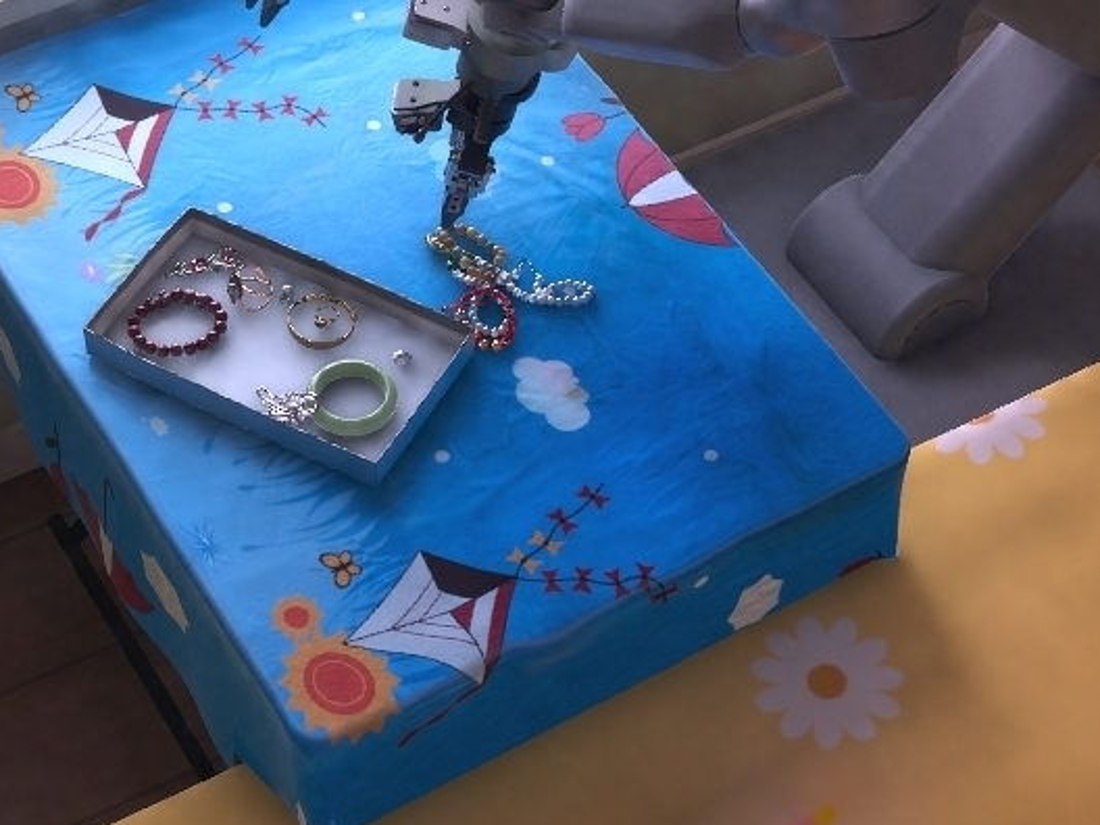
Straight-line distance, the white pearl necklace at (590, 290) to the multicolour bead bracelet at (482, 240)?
0.4 ft
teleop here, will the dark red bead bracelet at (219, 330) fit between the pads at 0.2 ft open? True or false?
false
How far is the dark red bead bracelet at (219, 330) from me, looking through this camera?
7.3 ft
